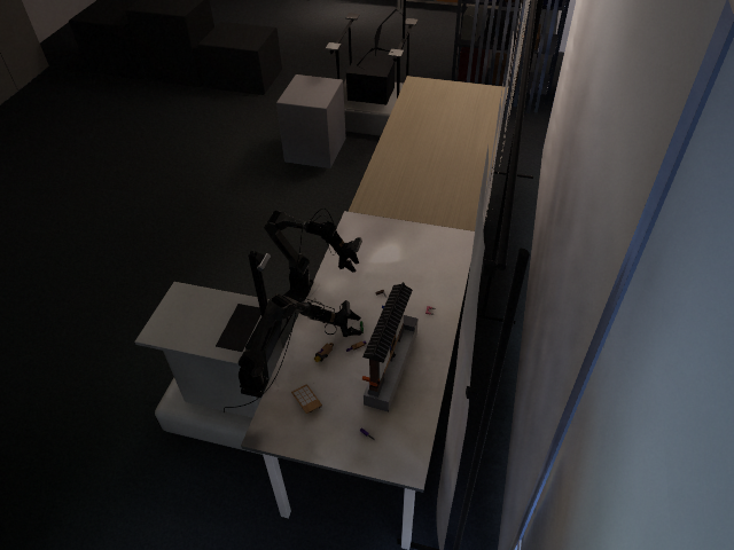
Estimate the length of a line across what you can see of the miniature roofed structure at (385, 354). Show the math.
Actual size ≈ 51.5 cm
Endpoints: (367, 405), (410, 288)
Size in pixels = √((410 − 367)² + (405 − 288)²) = 125 px
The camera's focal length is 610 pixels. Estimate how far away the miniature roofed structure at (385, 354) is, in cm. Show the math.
Depth = focal length × actual size ÷ size in pixels = 610 × 51.5 ÷ 125 = 251.3 cm
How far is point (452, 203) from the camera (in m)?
3.480
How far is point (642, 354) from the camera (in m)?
0.983
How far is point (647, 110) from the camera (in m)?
1.292
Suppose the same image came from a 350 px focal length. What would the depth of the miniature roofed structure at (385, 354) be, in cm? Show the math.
Depth = focal length × actual size ÷ size in pixels = 350 × 51.5 ÷ 125 = 144.2 cm
